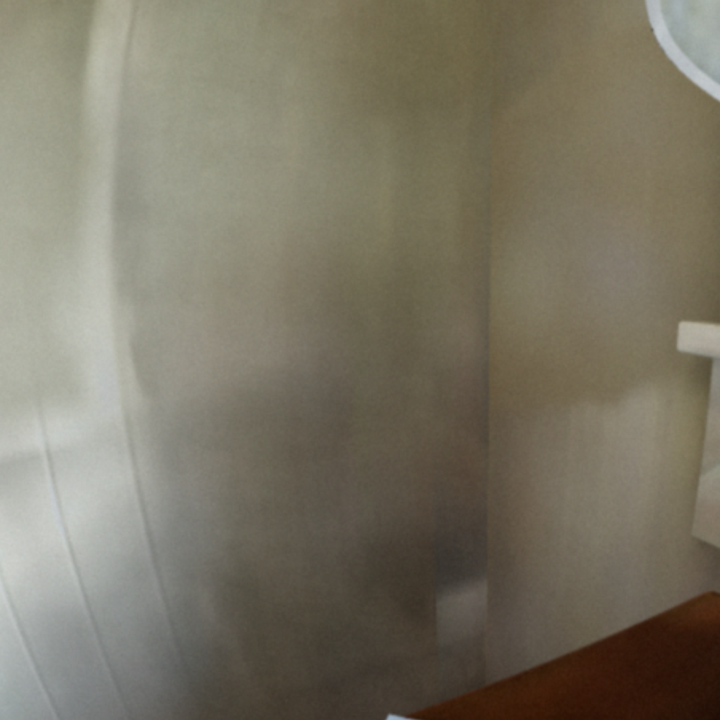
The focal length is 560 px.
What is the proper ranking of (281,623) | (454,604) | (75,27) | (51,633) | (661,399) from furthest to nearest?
(454,604) > (281,623) > (51,633) > (75,27) > (661,399)

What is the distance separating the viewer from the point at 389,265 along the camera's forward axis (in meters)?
0.586

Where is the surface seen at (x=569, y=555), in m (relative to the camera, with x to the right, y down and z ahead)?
(0.214, 0.198, 0.525)

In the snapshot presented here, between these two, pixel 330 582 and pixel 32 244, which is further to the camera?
pixel 330 582

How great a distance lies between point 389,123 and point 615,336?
31.9 centimetres

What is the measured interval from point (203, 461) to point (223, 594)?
147 mm

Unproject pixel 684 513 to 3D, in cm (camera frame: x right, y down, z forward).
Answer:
(26.0, 11.6, 38.7)

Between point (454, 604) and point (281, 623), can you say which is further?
point (454, 604)

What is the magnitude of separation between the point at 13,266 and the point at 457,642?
68.4 centimetres

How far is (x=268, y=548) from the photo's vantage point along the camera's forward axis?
0.566m

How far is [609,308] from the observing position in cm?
46.3

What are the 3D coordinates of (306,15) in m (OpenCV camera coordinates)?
(-0.072, -0.359, 0.518)

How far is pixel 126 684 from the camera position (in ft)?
1.678

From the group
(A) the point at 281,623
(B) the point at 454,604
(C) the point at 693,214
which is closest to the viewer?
(C) the point at 693,214

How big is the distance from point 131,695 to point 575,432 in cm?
55.4

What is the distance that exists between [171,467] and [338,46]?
0.447 metres

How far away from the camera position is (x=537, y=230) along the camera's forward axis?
548mm

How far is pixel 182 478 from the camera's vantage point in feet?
1.730

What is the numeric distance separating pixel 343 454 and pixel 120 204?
13.31 inches

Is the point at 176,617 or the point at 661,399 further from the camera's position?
the point at 176,617

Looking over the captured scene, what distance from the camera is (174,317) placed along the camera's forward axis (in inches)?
20.16

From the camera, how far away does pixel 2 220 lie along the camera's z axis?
441 millimetres

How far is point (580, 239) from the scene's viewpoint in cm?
49.1
